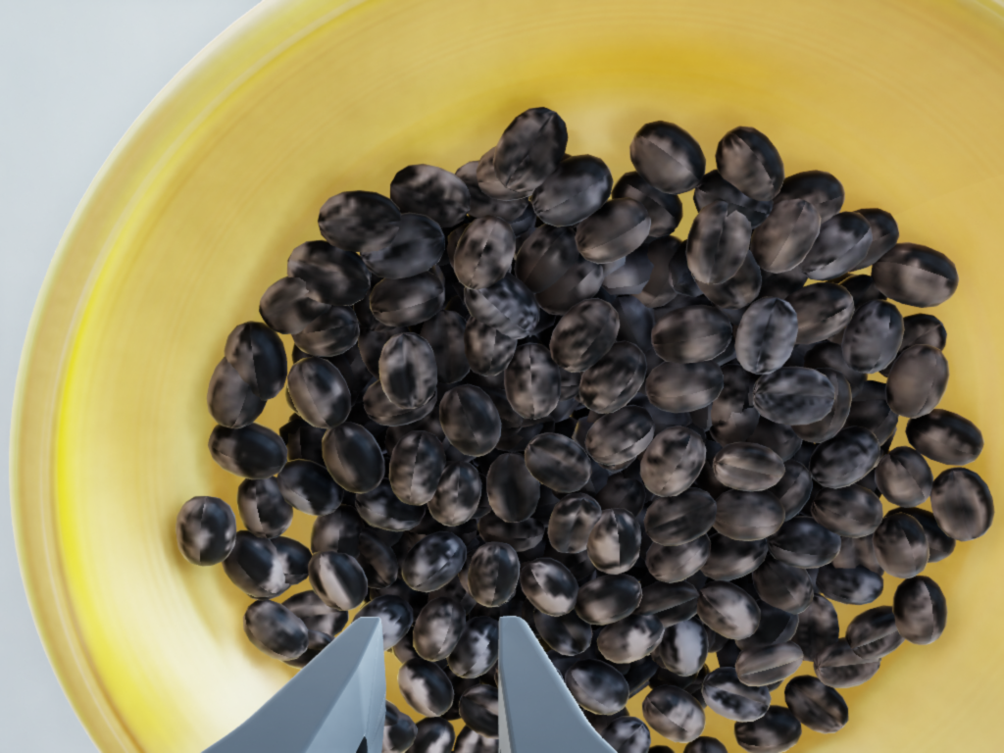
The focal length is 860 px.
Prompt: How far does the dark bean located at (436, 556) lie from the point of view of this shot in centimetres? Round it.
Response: Estimated at 13 cm.

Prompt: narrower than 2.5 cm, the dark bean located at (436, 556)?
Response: Yes.

